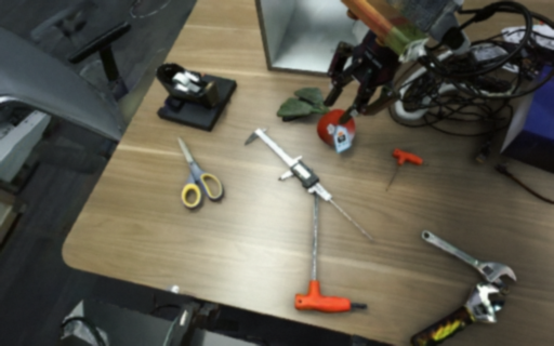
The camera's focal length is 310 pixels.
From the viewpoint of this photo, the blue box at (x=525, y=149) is 580 mm away.
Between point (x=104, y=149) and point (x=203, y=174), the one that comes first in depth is point (x=203, y=174).
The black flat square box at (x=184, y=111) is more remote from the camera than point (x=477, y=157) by 142 mm.
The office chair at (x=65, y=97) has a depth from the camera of 825 mm.
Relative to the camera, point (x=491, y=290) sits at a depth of 500 mm.
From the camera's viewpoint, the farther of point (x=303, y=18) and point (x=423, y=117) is point (x=303, y=18).
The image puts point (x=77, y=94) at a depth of 917 mm.
